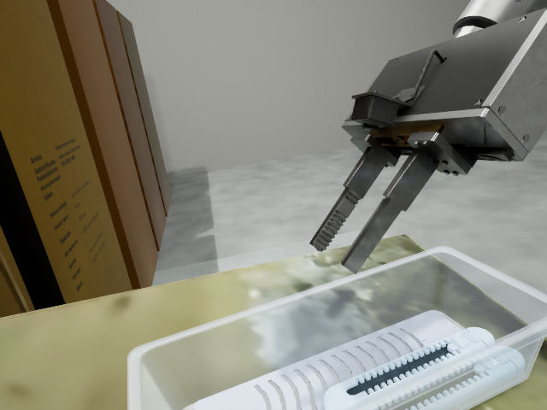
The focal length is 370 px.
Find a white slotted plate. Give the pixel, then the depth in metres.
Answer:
(245, 396), 0.284 metres

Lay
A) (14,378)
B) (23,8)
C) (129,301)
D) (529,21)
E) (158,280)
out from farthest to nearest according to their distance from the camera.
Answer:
(158,280) > (23,8) > (129,301) > (14,378) > (529,21)

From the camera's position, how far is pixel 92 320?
0.417m

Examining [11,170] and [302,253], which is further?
[302,253]

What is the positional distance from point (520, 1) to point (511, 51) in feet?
0.300

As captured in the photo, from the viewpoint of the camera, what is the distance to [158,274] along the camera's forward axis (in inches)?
82.19

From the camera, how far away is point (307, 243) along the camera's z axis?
2.229 metres

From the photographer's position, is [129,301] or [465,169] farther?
[129,301]

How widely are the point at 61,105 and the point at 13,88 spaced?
281 millimetres

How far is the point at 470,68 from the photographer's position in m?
0.234

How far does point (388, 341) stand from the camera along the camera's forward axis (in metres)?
0.320

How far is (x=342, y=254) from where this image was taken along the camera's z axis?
1.608 ft

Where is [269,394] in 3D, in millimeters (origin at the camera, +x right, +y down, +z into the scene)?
(-3, 146, 284)

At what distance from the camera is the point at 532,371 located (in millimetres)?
281

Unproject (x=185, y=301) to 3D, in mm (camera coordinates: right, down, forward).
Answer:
(-104, 113, 431)

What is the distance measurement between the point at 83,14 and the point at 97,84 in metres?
0.304

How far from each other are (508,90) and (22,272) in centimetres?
102.2

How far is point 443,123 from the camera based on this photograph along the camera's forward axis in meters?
0.232
